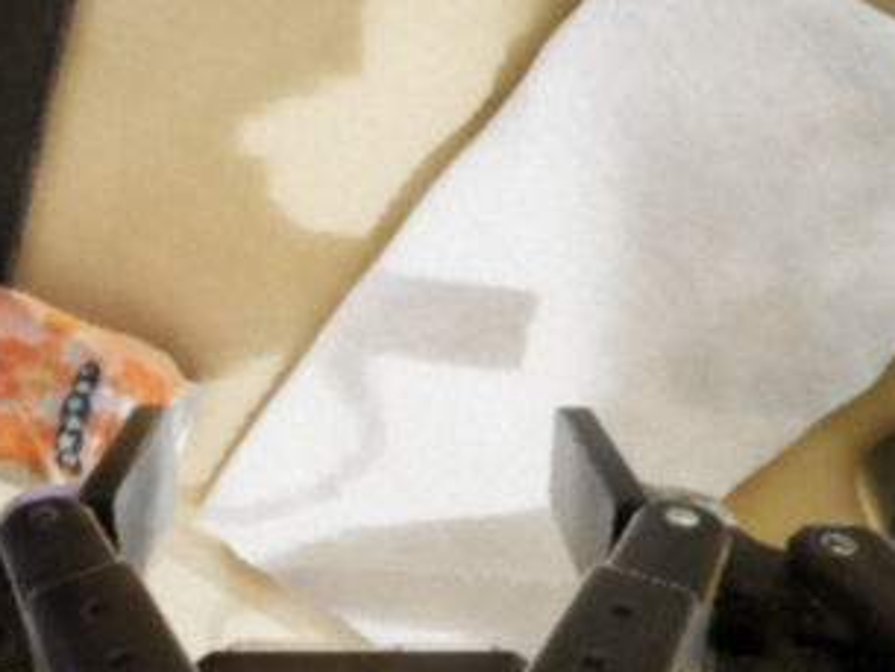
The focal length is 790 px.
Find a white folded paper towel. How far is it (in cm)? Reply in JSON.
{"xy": [632, 215], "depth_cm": 19.4}
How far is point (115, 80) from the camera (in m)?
0.270
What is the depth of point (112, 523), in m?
0.117
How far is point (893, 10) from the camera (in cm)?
19.1
